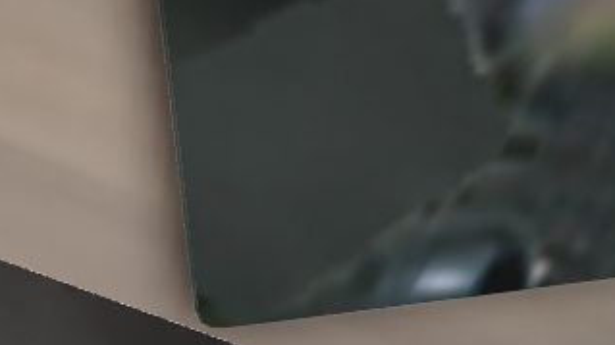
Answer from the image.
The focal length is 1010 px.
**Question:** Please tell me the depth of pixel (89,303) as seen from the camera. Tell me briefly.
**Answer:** Pixel (89,303) has a depth from the camera of 31.5 inches.

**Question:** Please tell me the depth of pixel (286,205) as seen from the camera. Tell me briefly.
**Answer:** Pixel (286,205) has a depth from the camera of 10.7 inches.

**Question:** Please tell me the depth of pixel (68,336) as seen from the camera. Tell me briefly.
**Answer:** Pixel (68,336) has a depth from the camera of 30.2 inches.

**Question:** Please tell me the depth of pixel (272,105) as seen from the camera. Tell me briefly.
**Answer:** Pixel (272,105) has a depth from the camera of 10.0 inches.

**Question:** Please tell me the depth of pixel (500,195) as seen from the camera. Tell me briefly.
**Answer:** Pixel (500,195) has a depth from the camera of 11.2 inches.

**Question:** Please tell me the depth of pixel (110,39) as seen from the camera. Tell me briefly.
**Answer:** Pixel (110,39) has a depth from the camera of 9.8 inches.

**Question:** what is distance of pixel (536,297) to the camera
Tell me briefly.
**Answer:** Relative to the camera, pixel (536,297) sits at a depth of 12.7 inches.

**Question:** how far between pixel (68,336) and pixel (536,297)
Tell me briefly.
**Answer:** The Euclidean distance from pixel (68,336) to pixel (536,297) measures 20.3 inches.

